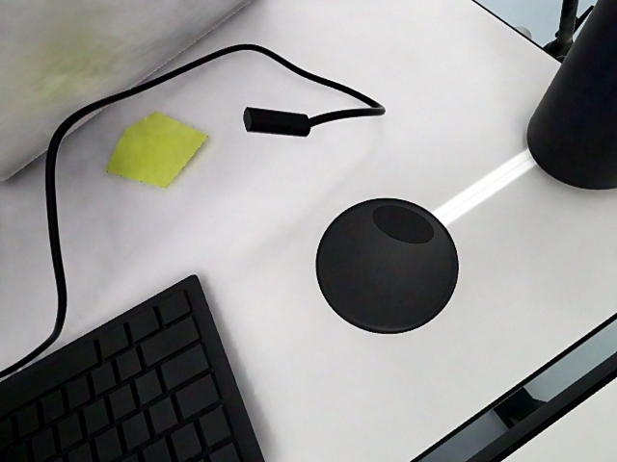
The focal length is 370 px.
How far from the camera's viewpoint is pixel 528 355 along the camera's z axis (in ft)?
0.669

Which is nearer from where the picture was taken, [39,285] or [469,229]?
[469,229]

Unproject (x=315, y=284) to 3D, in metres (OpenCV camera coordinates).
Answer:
(0.005, 0.036, 0.244)

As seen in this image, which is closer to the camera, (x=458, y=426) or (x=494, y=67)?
(x=458, y=426)

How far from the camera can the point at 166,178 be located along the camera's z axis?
0.970ft

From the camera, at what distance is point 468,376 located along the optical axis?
8.14 inches

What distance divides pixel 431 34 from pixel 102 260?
12.38 inches

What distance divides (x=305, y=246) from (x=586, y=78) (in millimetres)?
176

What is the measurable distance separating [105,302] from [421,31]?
1.061 ft

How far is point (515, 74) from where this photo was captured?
0.858 feet

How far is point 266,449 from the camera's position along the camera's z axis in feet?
0.713

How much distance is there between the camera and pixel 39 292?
11.44 inches

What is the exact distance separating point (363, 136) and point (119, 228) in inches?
8.13

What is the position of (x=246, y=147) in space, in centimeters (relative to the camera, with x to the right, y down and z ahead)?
(-5.0, -6.7, 29.2)

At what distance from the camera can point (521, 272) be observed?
0.218 m

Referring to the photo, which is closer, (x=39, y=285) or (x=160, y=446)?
(x=160, y=446)

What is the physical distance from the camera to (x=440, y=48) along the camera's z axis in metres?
0.283
